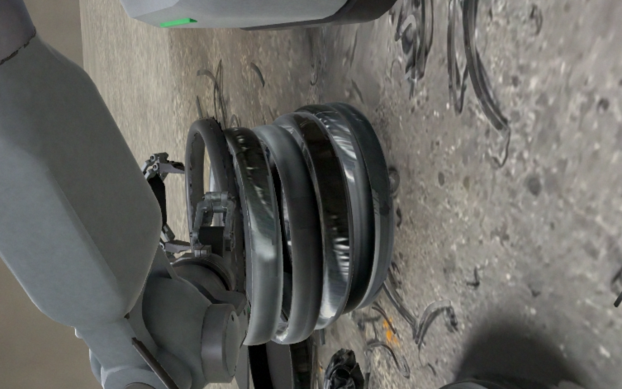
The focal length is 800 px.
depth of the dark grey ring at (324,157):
33.7 inches
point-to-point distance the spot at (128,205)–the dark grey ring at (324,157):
14.5 inches
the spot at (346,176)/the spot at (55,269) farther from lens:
The spot at (346,176)
